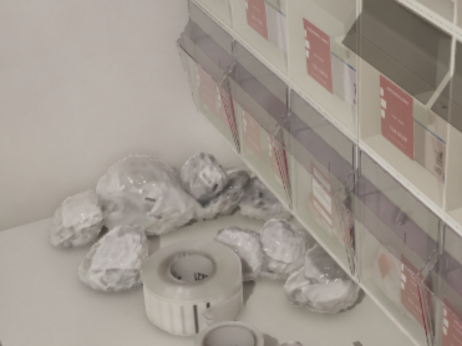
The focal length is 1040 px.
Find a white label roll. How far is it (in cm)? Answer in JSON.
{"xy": [189, 295], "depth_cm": 162.9}
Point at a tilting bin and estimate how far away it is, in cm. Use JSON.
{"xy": [267, 106], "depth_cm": 160.9}
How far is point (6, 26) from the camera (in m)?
1.753
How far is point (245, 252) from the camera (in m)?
1.752
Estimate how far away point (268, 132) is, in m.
1.583
